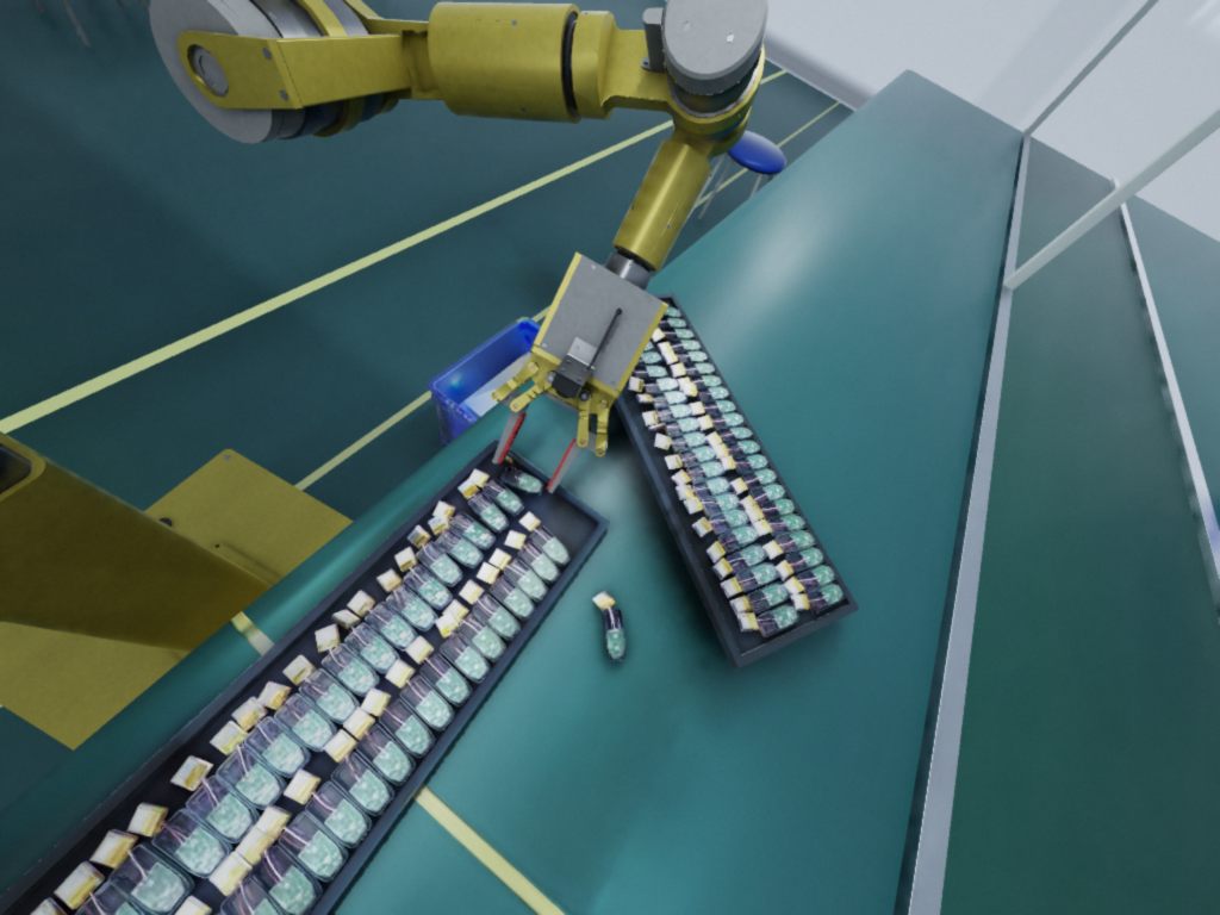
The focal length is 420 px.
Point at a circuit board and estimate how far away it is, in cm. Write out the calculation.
Pixel: (274, 871)
Edge pixels: (241, 841), (312, 906)
Size in pixels = √((312 - 241)² + (906 - 841)²) = 96 px
Physical size ≈ 6.4 cm
Depth = focal length × physical size / size in pixels = 420 × 6.4 / 96 = 28.0 cm
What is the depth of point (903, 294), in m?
0.921
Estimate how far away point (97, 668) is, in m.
0.724
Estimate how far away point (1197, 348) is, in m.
1.183
